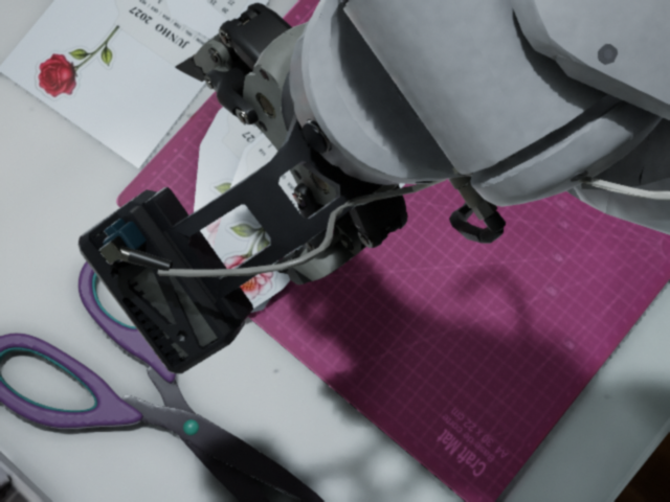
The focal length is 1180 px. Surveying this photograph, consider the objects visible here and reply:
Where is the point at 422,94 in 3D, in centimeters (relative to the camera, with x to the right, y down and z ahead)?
(2.6, -4.6, 34.7)

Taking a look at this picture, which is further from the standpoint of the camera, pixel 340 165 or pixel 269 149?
pixel 269 149

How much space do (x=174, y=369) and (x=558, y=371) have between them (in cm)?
34.1

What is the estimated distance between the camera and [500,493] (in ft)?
2.365

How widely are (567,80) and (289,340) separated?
42.9 centimetres

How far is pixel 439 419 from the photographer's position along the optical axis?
2.390 feet

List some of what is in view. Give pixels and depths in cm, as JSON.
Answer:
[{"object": "purple scissors", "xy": [227, 469], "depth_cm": 71.0}]

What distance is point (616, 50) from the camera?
1.021 feet

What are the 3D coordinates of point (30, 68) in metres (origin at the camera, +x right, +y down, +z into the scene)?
(-0.195, -0.117, 0.756)

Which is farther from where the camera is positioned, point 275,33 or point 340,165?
point 275,33

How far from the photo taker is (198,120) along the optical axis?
2.488 ft

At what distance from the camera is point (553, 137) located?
0.346 meters

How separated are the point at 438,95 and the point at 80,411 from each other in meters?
0.431

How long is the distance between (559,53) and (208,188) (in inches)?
17.82

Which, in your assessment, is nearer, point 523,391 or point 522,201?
point 522,201

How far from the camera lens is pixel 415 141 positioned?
0.411 m

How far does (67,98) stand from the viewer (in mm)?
753

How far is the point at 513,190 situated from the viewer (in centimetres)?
34.8
